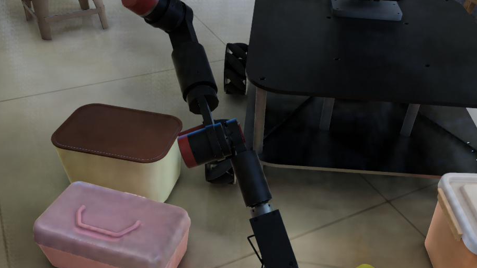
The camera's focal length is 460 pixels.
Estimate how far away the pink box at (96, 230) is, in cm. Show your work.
True span ≈ 26.3 cm
Endpoints: (41, 213), (182, 256)
Apparent span = √((182 − 41)² + (256 − 213)²) = 147 px
Distance from the camera = focal length × true span ÷ apparent span = 460 × 26.3 ÷ 147 = 82.3 cm
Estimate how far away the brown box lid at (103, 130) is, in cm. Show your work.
True span ≈ 25.0 cm
Endpoints: (62, 123), (174, 142)
Apparent span = √((174 − 62)² + (142 − 123)²) = 114 px
Distance from the camera = focal length × true span ÷ apparent span = 460 × 25.0 ÷ 114 = 100.9 cm
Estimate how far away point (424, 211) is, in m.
1.05
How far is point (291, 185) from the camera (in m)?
1.10
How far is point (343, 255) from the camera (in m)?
0.94
